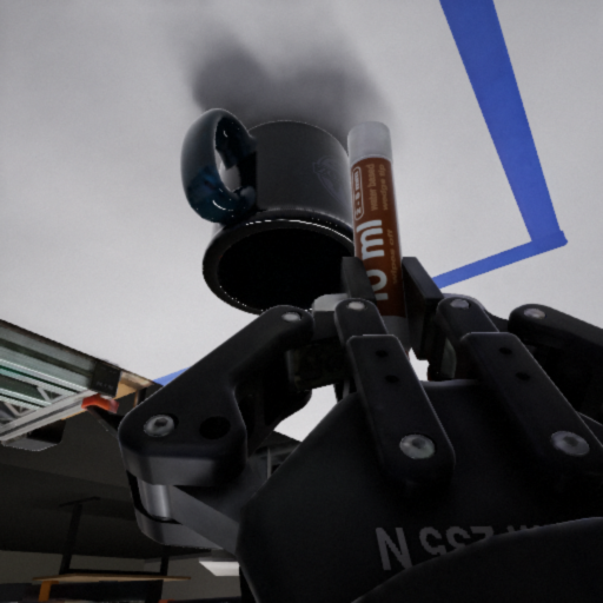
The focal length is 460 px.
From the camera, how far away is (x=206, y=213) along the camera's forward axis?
0.252 m

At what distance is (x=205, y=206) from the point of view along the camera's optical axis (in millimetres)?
248

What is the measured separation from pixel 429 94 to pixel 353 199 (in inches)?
6.15

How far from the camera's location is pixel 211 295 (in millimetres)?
463

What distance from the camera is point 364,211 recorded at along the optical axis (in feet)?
0.551

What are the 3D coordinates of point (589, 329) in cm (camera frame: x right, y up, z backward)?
(7.3, -0.7, -11.6)

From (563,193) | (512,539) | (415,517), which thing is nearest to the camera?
(512,539)

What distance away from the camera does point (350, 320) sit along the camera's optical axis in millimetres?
119

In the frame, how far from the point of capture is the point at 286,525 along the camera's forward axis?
2.70 inches

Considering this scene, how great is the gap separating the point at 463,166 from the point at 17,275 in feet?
1.316

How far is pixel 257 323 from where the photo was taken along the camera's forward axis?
0.386 feet

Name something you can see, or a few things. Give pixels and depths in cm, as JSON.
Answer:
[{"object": "marker", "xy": [376, 224], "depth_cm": 16.4}]

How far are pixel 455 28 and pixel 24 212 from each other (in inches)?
13.07

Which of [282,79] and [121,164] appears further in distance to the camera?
[121,164]

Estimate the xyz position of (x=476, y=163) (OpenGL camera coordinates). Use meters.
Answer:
(0.127, 0.101, -0.333)

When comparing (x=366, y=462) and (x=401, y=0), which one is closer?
(x=366, y=462)

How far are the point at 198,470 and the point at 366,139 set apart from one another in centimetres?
14.1

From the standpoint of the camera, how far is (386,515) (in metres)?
0.070
